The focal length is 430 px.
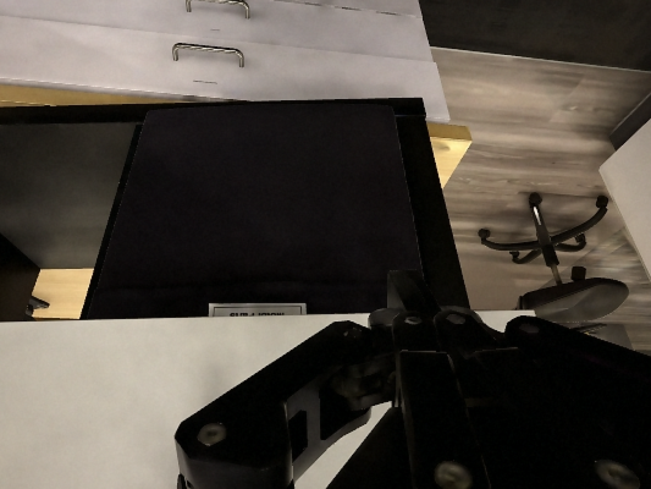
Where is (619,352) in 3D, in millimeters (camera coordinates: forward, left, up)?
(107, -71, -26)

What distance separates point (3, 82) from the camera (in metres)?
0.59

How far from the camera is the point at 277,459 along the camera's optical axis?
77 millimetres

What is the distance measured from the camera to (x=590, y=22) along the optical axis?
1434 millimetres

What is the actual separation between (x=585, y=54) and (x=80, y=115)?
1.65 m

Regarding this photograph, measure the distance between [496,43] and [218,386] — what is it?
5.302 feet

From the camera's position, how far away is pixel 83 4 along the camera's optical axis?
697mm

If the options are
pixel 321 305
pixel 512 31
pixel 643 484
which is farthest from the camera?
pixel 512 31

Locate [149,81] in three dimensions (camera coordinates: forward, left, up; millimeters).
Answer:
(623, 260, 241)

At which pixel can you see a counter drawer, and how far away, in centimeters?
[152,66], 63.9 centimeters

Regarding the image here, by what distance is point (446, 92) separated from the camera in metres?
1.65

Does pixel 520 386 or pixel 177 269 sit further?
pixel 177 269

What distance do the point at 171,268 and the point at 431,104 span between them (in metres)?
0.49

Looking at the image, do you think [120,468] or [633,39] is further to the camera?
[633,39]

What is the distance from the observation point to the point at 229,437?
0.08 metres

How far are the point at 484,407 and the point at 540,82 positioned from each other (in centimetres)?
183.2

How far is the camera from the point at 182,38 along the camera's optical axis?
68.3 cm

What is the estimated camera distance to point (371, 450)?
3.25 inches
